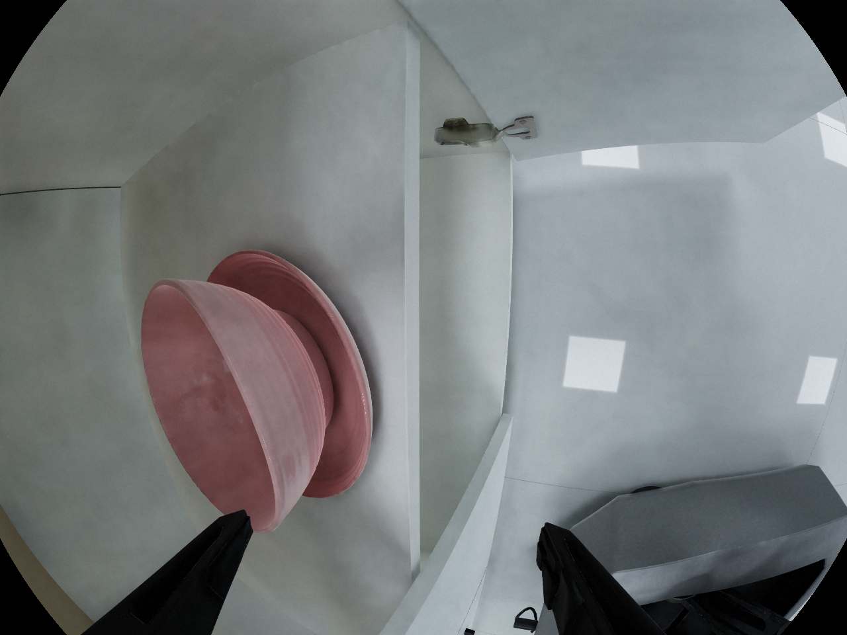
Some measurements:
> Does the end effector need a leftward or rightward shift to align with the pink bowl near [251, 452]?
Left.
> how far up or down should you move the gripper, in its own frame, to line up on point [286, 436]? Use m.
0.011 m up.
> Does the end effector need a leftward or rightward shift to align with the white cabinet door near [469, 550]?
Right.
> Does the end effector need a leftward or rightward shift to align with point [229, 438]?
Left.
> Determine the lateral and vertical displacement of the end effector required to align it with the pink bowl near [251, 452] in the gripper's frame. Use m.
0.112 m to the left, then 0.053 m down.
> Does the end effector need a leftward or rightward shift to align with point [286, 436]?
Left.
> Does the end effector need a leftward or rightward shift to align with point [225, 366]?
Left.
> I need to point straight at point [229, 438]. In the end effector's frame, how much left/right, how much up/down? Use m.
0.132 m to the left, then 0.046 m down.
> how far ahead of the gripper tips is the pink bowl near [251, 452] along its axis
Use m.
0.107 m.
